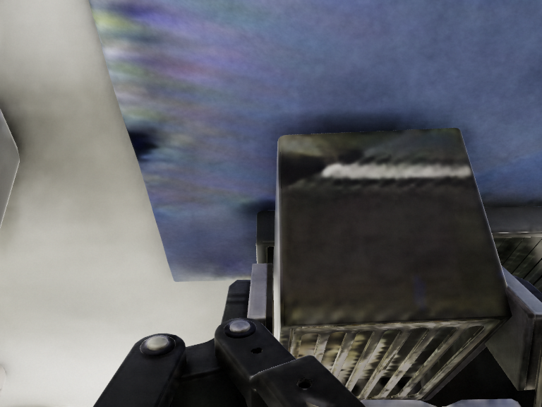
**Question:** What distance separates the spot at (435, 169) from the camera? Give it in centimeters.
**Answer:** roughly 16.1 cm

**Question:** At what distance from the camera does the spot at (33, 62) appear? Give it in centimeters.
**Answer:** roughly 16.5 cm

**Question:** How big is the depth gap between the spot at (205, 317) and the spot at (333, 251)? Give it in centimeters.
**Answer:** roughly 20.8 cm

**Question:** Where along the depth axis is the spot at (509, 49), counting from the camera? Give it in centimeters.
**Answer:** roughly 15.4 cm

